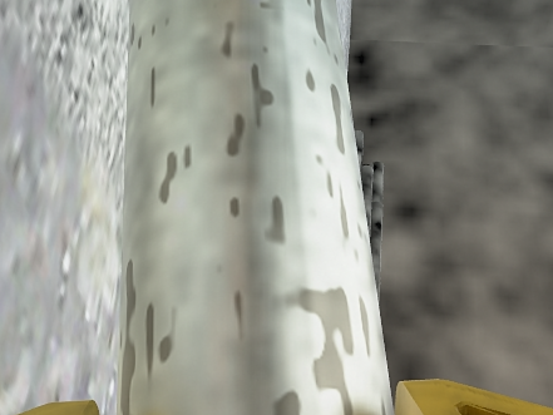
The difference in camera distance, the spot at column 327, row 84 minus the spot at column 57, row 413, is 28 millimeters.
distance from the spot at column 57, row 413 to the spot at column 184, row 319 is roughly 17 millimeters
In camera coordinates, the spot at column 449, row 391 has a depth of 84 millimeters.
Relative to the camera, the spot at column 144, row 159 sits at a depth of 106 millimeters.
Along the camera's viewing axis, the spot at column 184, row 319 is 92 millimeters out.
In this image, the depth of the spot at column 245, row 354 is roughly 88 millimeters.
